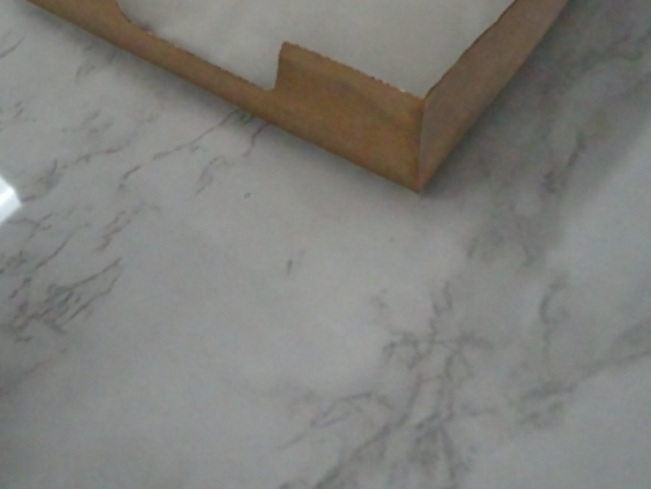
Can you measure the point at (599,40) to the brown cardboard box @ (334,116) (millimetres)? 123 mm
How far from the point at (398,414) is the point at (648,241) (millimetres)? 116 mm
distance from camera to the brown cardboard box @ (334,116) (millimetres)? 458 mm
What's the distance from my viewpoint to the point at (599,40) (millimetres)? 503 mm
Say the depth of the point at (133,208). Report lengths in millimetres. 473 mm
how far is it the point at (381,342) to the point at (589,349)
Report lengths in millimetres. 73 mm
